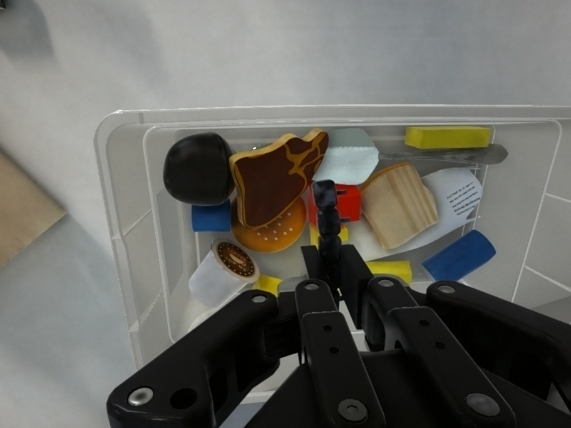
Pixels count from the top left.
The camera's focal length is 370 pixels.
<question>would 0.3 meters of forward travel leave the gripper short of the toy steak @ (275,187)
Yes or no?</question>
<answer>No</answer>
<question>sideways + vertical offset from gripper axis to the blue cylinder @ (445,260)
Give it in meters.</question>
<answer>Aligning the claw with the blue cylinder @ (445,260) in the end effector's frame takes 0.139 meters to the right and 0.068 meters down.</answer>
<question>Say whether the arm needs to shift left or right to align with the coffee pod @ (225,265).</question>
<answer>Left for the coffee pod @ (225,265).</answer>
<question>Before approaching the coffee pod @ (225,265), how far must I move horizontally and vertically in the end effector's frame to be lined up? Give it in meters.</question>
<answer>Move the gripper 0.059 meters to the left and 0.052 meters down.</answer>
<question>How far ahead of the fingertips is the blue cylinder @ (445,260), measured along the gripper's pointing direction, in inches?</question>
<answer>Roughly 5.8 inches.</answer>
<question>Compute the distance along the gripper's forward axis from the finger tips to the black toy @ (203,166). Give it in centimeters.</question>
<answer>9.7 centimeters more.</answer>
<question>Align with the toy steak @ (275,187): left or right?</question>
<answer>I'd say left.</answer>
